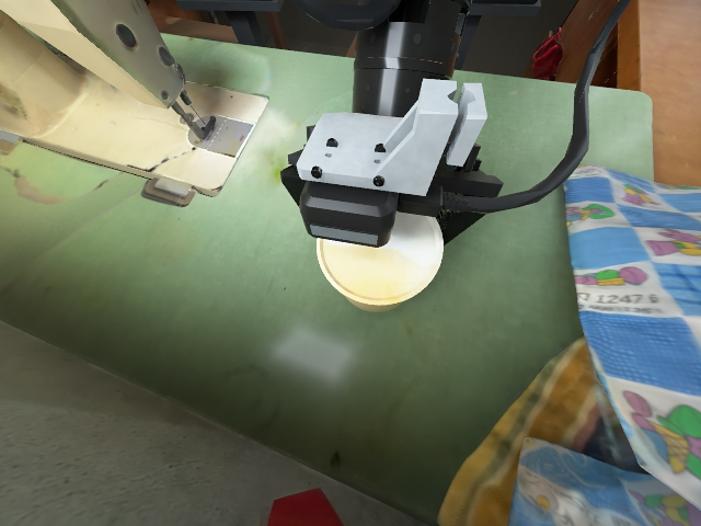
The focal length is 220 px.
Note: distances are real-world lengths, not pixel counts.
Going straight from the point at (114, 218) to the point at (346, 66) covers 398 millimetres.
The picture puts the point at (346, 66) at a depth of 333 millimetres.
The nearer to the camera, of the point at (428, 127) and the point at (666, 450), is the point at (428, 127).
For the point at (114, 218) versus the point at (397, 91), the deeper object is the point at (114, 218).
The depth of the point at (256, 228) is 267 millimetres.
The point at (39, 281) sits 273 millimetres from the camera.
